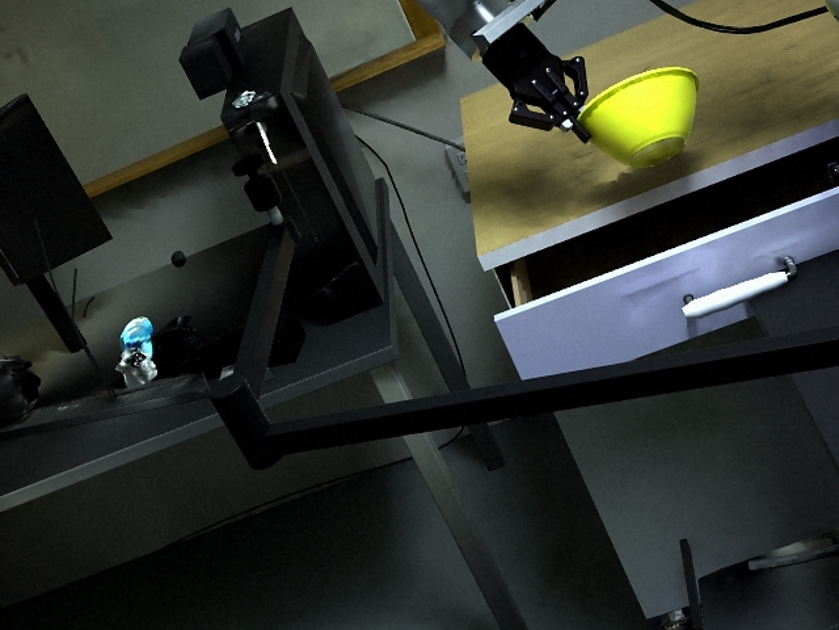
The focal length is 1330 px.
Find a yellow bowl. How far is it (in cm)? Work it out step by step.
Position in the image: (628, 113)
Endpoints: (594, 145), (695, 94)
Apparent size = √((695 − 594)² + (145 − 94)²) = 113 px
True size ≈ 14.5 cm
Depth = focal length × true size ÷ apparent size = 1330 × 14.5 ÷ 113 = 170.7 cm
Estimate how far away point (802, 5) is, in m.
2.137
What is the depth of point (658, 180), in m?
1.831
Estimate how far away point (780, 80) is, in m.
1.938
